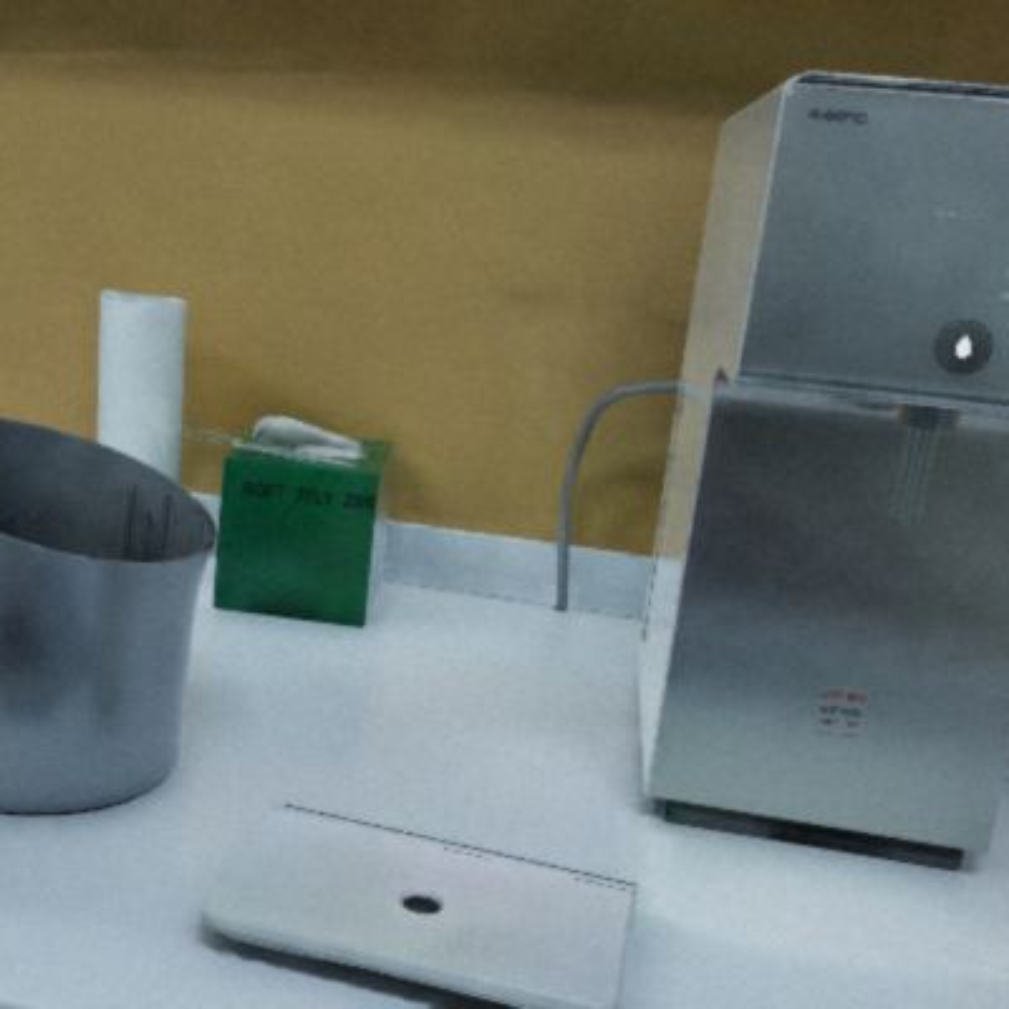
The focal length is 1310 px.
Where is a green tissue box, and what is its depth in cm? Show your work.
Position in the image: (329, 548)
Endpoints: (271, 615), (286, 446)
Apparent size = √((286 - 271)² + (615 - 446)²) = 170 px
Physical size ≈ 12.5 cm
Depth = focal length · physical size / apparent size = 1310 · 12.5 / 170 = 96.3 cm
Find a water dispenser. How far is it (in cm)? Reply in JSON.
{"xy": [851, 591], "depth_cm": 66.7}
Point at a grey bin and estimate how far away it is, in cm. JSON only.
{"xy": [71, 674], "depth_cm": 63.6}
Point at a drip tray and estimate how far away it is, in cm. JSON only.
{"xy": [311, 947], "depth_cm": 54.1}
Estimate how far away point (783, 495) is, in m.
0.662
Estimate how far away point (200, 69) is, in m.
1.035
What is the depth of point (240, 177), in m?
1.050
